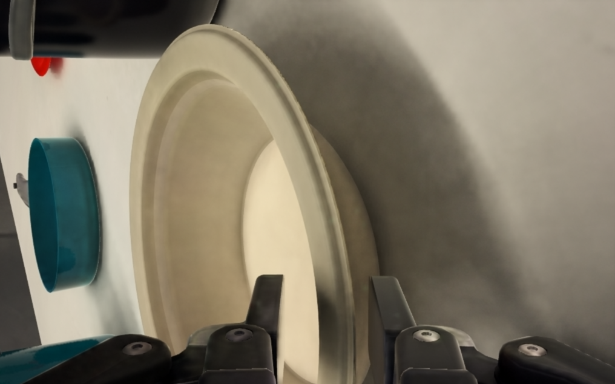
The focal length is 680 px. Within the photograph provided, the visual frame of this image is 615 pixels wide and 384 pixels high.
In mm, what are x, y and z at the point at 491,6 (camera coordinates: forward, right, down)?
(159, 43, -43)

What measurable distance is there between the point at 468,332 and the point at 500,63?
2.68 inches

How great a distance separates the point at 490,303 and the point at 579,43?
2.57 inches

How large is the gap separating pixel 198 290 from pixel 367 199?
0.340ft

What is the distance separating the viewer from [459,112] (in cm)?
17.1

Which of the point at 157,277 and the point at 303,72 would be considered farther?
the point at 157,277

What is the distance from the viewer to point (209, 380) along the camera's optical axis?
0.104 metres

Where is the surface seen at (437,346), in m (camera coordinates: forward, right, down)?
(0.126, 0.024, 0.028)

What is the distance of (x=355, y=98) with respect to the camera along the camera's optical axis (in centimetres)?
20.8

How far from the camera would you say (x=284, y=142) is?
17.2 cm

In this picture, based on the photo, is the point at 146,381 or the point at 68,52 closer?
the point at 146,381

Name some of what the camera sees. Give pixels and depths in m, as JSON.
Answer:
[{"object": "teal frying pan", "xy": [64, 165], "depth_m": 0.466}]

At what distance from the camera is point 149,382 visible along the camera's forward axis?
0.394ft

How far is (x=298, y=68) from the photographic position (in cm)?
23.4

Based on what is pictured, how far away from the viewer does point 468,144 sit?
170 mm

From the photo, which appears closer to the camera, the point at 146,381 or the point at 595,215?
the point at 146,381

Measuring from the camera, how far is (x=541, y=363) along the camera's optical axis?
0.119 m

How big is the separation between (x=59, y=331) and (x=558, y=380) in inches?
23.32
